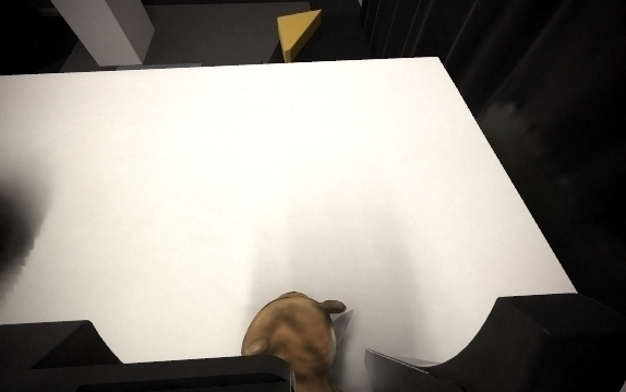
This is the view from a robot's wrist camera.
Along the camera's viewing axis, pixel (143, 85) is 0.323 meters out.
Between pixel (216, 60) and pixel (609, 189), the more distant from the lens is pixel (216, 60).
The camera sees pixel (466, 99) at a depth of 0.646 meters.
Pixel (291, 22) sits deeper in the scene than pixel (182, 344), by 0.987 meters.
Relative to the camera, pixel (352, 123) sits at a depth of 0.300 meters.
The Euclidean distance from pixel (352, 123) to pixel (182, 344) measures 0.274 meters.
